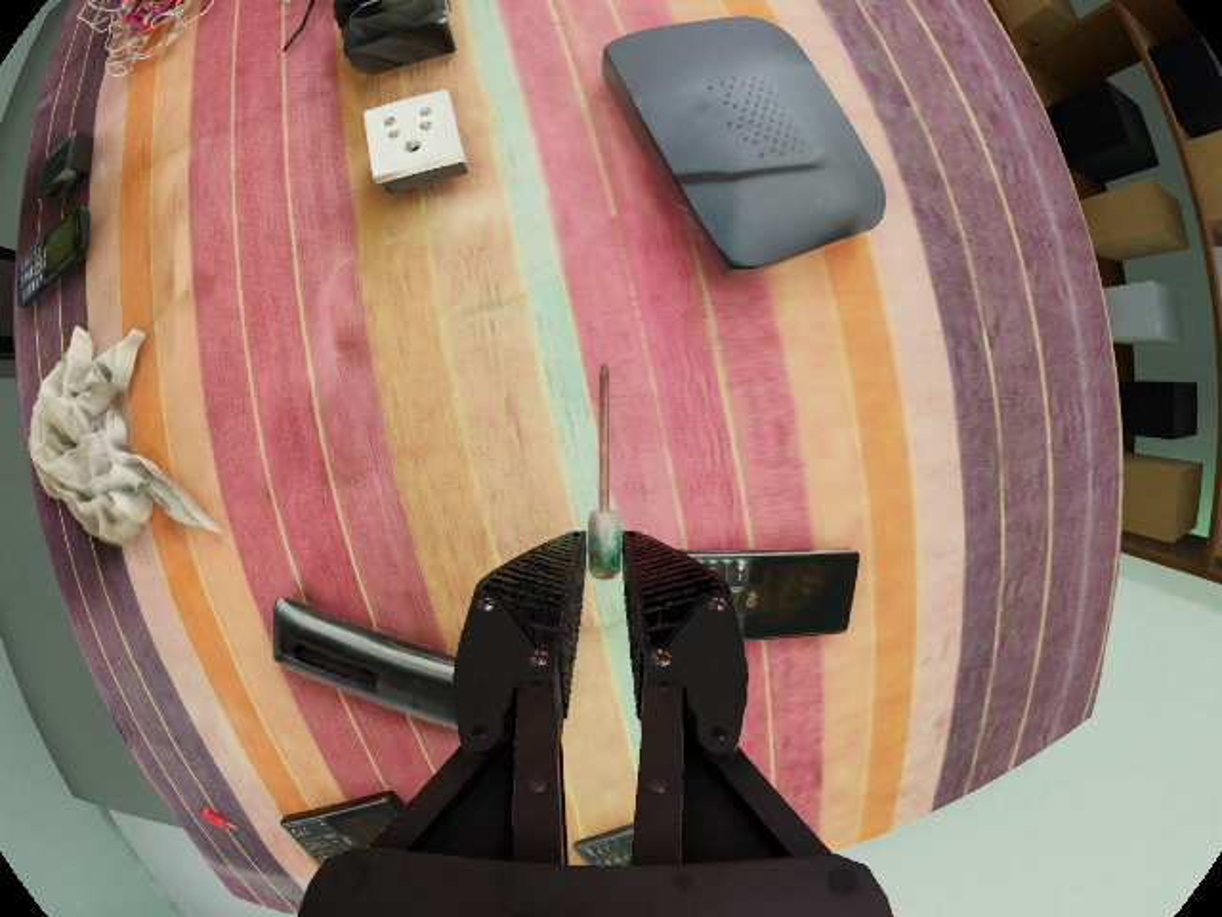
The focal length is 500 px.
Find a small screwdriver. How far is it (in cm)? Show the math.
Position in the image: (602, 524)
Edge pixels: (604, 365), (604, 580)
Span in pixels = 580 - 365 = 215 px
Physical span ≈ 7.5 cm
Distance = focal length × physical span / span in pixels = 500 × 7.5 / 215 = 17.4 cm
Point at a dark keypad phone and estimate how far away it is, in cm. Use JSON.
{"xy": [86, 245], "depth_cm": 20.2}
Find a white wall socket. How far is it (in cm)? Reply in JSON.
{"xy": [398, 134], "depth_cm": 20.9}
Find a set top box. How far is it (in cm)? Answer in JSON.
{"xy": [757, 107], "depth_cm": 22.0}
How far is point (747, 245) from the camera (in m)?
0.226
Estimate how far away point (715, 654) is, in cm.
10.7
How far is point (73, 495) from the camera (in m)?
0.216
